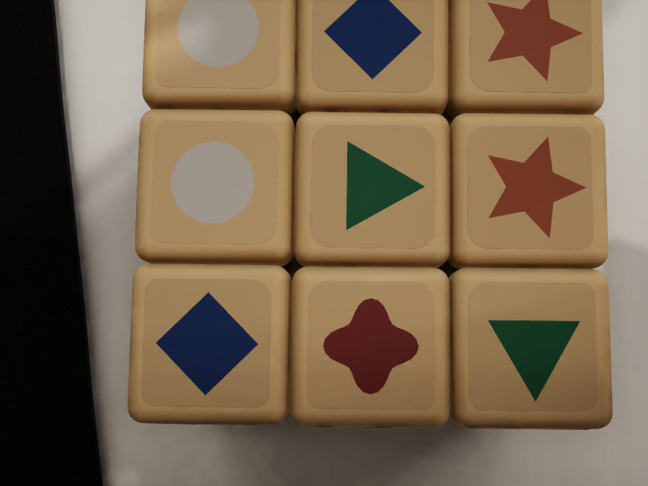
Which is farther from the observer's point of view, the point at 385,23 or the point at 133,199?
the point at 133,199

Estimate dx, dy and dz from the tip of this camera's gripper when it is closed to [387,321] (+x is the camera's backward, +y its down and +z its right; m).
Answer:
(0.000, 0.001, 0.005)

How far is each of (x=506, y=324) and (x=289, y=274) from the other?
0.089 ft

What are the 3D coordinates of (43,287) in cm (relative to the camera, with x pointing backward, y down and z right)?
(-15.6, 0.8, -5.0)

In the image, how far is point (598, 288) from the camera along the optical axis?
10.1 cm

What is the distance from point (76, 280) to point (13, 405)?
0.024 metres

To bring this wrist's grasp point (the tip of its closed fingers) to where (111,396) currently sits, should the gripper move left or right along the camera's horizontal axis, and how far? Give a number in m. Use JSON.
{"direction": "left", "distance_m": 0.041}

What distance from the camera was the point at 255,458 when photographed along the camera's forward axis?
0.156 m

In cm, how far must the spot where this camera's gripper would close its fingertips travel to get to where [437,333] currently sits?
1.1

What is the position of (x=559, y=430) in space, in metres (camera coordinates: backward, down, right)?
(-0.156, 0.034, 0.043)

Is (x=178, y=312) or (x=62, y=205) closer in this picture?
(x=178, y=312)

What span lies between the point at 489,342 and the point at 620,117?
81 millimetres

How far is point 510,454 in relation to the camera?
0.156m

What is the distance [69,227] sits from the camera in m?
0.157

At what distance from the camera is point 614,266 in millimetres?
160

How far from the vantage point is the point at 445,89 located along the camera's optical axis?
0.106 meters

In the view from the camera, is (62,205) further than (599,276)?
Yes

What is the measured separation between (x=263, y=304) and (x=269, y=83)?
0.027 metres

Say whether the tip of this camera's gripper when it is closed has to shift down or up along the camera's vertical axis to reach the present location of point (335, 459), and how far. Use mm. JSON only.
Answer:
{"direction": "down", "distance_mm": 31}

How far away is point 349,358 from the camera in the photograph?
10.1 cm

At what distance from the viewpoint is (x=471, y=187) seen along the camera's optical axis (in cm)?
10.3

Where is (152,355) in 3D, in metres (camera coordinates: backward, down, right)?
(-0.101, 0.013, -0.020)

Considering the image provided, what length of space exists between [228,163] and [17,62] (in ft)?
0.252

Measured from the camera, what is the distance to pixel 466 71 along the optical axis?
0.105 meters
